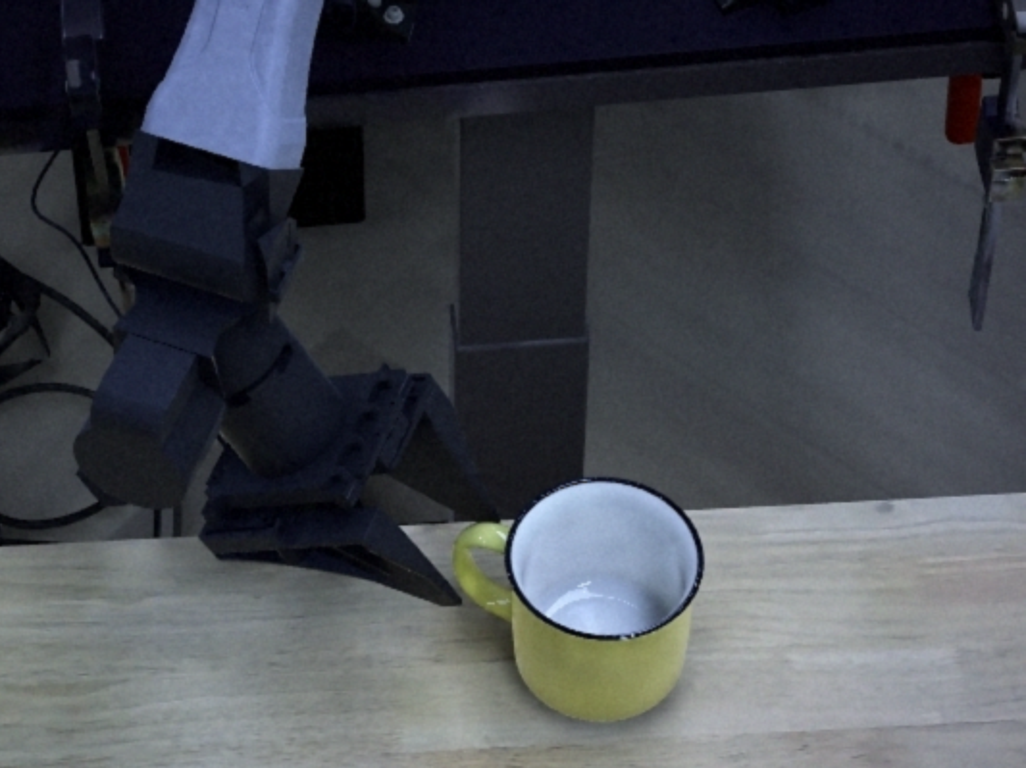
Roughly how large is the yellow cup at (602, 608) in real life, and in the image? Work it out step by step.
Physical span ≈ 11.8 cm
Edge pixels: (544, 491), (652, 706)
Span in pixels = sqrt((652 - 544)^2 + (706 - 491)^2) = 241 px
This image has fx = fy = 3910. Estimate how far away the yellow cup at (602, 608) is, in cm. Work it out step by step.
Depth = focal length * physical span / span in pixels = 3910 * 11.8 / 241 = 191.4 cm
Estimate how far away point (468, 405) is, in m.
2.40
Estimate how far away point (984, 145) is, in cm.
213.2
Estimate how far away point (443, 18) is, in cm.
209.1
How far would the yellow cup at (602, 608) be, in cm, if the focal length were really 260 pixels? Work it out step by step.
Depth = focal length * physical span / span in pixels = 260 * 11.8 / 241 = 12.7 cm
